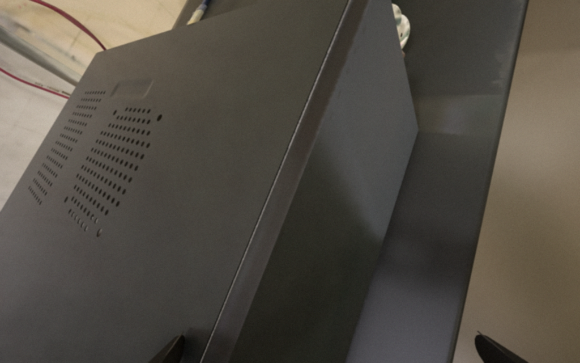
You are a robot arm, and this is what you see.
- How far forward until the jaws are level with pixel (257, 24)? (in cm)
- 6.7 cm
- How do I reposition the tool tip sideways and up or down so it's aimed at the dark grey panel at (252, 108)? (in cm)
- 3.1 cm to the left; 8.1 cm up
- In the wrist cam view, is pixel (126, 152) up or down from where the gripper points, and by how much? (in cm)
- 5.6 cm up
- Tell me the gap between the fingertips and pixel (211, 93). (in cm)
- 12.2 cm
- So is pixel (257, 24) left of the fingers, or right of them?
- left
